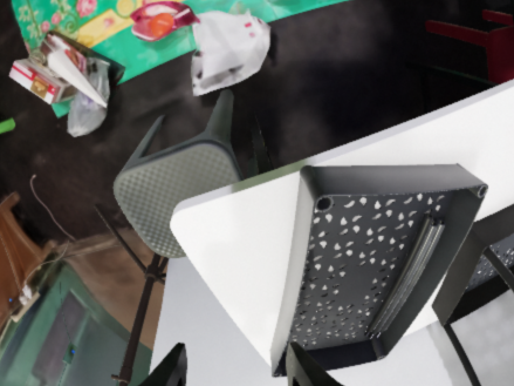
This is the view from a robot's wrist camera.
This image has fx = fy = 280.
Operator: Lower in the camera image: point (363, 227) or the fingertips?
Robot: the fingertips
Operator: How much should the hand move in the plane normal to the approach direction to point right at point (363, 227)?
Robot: right: 13.2 cm, then down: 1.5 cm
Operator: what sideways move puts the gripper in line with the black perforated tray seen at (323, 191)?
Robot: right: 6.3 cm
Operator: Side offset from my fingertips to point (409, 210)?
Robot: right: 18.5 cm
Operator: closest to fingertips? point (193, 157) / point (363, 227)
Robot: point (363, 227)
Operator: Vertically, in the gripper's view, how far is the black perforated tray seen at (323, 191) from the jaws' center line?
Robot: up: 4.1 cm
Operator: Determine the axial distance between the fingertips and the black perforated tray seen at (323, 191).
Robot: about 9.9 cm
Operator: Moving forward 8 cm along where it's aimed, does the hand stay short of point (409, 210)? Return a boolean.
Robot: true
